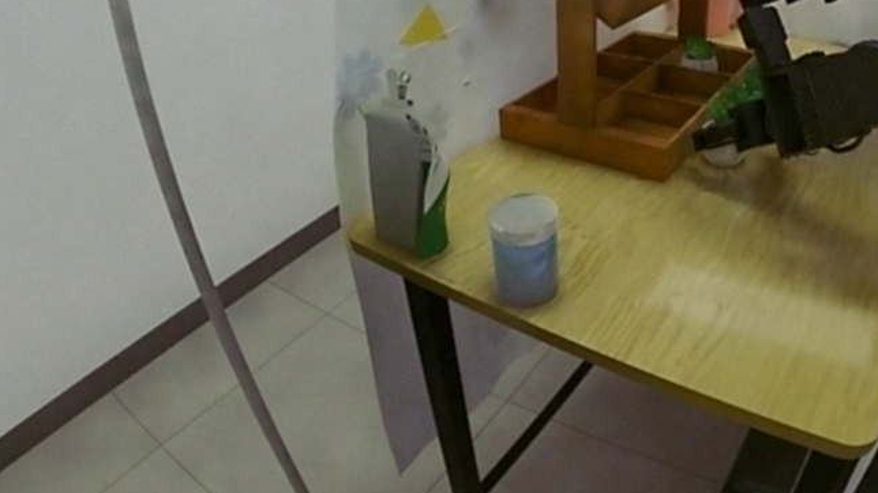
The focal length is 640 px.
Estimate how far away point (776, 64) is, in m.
0.649
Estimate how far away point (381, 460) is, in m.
1.247
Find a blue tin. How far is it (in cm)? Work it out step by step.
Pixel: (537, 263)
Opposite edges: (495, 272), (558, 268)
Apparent span = √((558 - 495)² + (272 - 268)²) = 63 px
True span ≈ 6.0 cm
Depth = focal length · true span / apparent span = 640 · 6.0 / 63 = 61.0 cm
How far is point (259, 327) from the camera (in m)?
1.641
